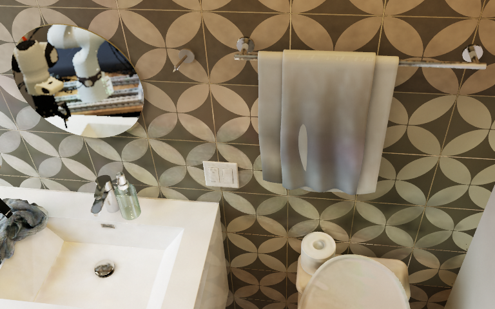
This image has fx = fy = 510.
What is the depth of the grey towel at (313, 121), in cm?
137.6
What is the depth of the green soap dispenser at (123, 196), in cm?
170.0
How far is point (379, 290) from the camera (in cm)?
169.3
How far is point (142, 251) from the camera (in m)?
1.80
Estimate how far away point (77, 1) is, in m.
1.32
